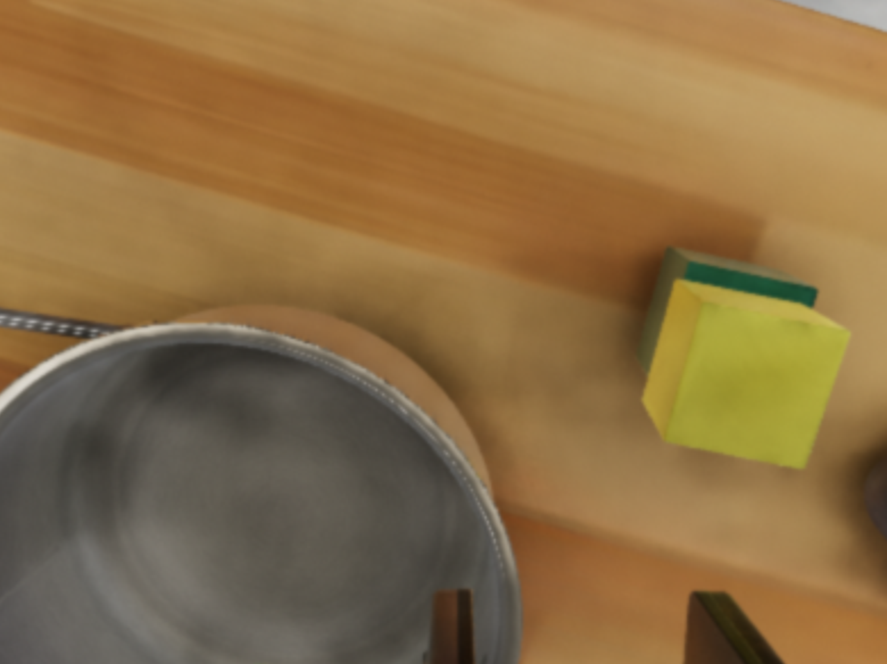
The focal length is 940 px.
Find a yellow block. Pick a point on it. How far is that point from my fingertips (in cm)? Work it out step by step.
Where the fingertips would meet: at (575, 629), depth ≈ 16.8 cm
Yellow block: at (751, 399), depth ≈ 18.3 cm
Forward = object depth − fingertip depth = 18.3 − 16.8 = 1.5 cm
Right of the fingertips ≈ 3.6 cm
Down from the fingertips ≈ -4.2 cm
Distance = √(forward² + right² + down²) = √(1.5² + 3.6² + (-4.2)²) = 5.7 cm
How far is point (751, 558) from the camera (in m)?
0.257
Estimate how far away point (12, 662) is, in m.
0.223
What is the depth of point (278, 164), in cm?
23.2
